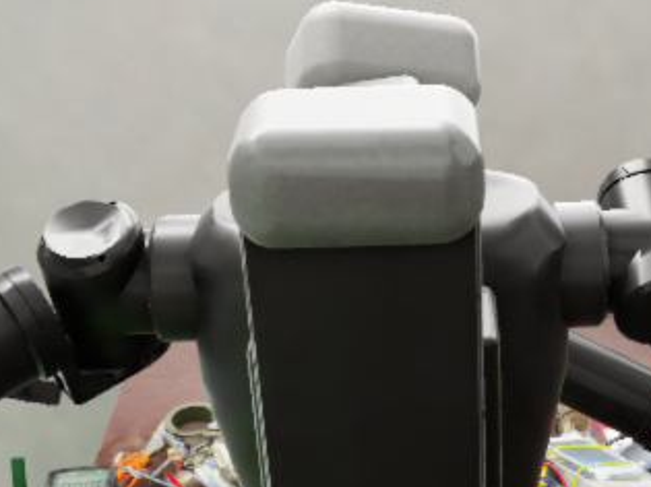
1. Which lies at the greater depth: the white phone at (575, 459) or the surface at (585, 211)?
The white phone at (575, 459)
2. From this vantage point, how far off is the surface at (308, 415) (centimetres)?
Around 86.7 cm
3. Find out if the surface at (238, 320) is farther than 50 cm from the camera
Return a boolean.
True
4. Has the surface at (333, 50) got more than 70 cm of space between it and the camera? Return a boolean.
True
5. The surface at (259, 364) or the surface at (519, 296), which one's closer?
The surface at (259, 364)
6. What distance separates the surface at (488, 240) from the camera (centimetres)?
Around 99.4 cm
